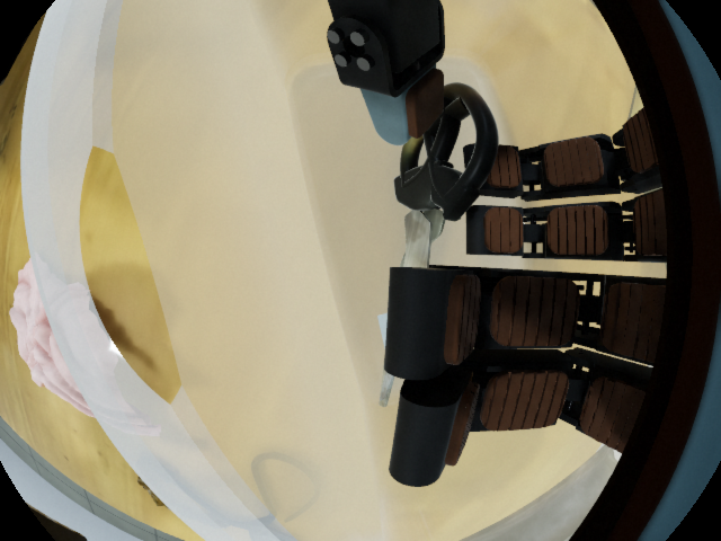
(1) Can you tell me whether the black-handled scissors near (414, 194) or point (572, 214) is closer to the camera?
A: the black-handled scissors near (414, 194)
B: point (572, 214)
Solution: B
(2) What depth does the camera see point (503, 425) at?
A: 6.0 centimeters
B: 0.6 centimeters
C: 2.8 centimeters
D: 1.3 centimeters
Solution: A
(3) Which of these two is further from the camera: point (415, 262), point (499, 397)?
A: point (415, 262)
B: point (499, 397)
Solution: A
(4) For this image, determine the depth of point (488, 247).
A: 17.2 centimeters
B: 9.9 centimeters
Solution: B
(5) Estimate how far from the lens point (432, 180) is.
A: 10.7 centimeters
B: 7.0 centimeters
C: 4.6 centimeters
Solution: A
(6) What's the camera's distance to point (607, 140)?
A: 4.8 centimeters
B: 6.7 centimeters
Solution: B
